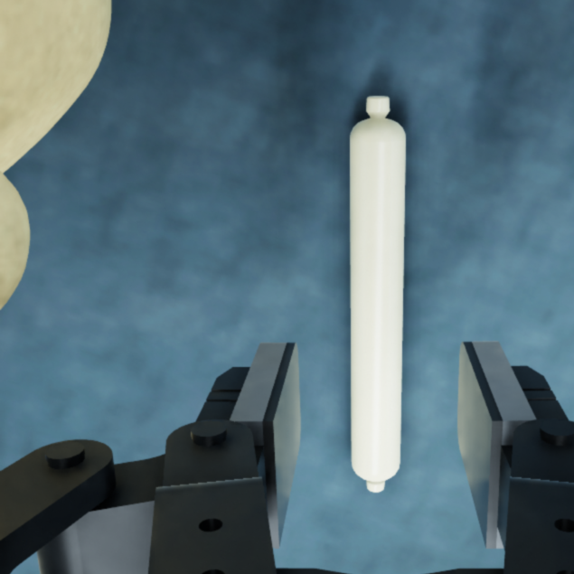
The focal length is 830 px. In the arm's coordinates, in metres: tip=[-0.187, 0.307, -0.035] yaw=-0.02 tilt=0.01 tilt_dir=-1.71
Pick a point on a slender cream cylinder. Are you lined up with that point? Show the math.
Slender cream cylinder: pixel (382, 174)
Where the gripper would land: (376, 329)
Error right in the picture ~ 0.001 m
Error up in the picture ~ 0.036 m
Picture right, in the arm's axes = (cos(yaw), sin(yaw)) = (cos(-0.02), sin(-0.02)) = (1.000, -0.020)
Picture up, in the arm's axes = (-sin(yaw), cos(yaw)) = (0.020, 1.000)
Move = error right * picture right + error up * picture up = 0.001 * (1.000, -0.020) + 0.036 * (0.020, 1.000) = (0.002, 0.036) m
Goal = tip + move = (-0.187, 0.307) + (0.002, 0.036) = (-0.185, 0.343) m
Length of the move = sqrt(0.002**2 + 0.036**2) = 0.036 m
Lined up (within 0.02 m)? 0.036 >= 0.02, so no
